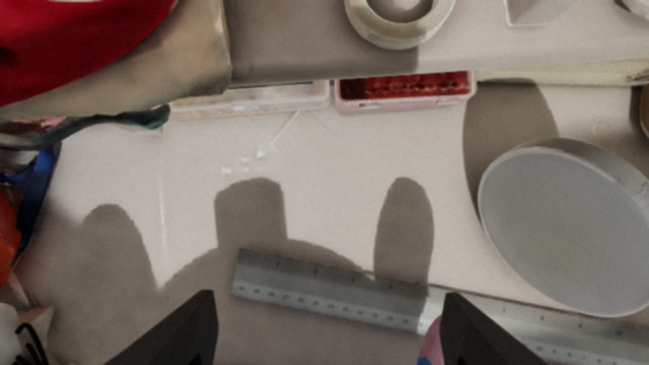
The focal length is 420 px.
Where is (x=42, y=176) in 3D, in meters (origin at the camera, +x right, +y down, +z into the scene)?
(-0.184, -0.004, 0.275)

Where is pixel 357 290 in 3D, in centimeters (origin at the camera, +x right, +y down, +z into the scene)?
(2.2, 7.1, 28.0)

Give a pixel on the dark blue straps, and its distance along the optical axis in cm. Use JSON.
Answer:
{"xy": [35, 196], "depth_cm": 27.6}

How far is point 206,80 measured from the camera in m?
0.160

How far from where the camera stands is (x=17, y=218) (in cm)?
27.4

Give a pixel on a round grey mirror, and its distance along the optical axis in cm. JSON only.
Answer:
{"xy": [564, 188], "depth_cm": 21.1}

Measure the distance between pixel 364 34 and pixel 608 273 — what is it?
0.170 m

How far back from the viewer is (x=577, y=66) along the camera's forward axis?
0.807 ft

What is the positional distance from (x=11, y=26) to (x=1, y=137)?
7.0cm

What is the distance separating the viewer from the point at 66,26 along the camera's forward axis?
0.333ft

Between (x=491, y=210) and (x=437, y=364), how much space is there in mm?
110

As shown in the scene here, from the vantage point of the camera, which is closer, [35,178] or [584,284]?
[584,284]

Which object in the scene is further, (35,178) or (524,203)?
(35,178)

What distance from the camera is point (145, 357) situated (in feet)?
0.236

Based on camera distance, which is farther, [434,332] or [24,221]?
[24,221]

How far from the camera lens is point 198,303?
0.311 feet

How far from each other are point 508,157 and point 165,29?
0.602 ft

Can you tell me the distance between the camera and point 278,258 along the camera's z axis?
280 mm

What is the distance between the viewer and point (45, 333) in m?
0.263
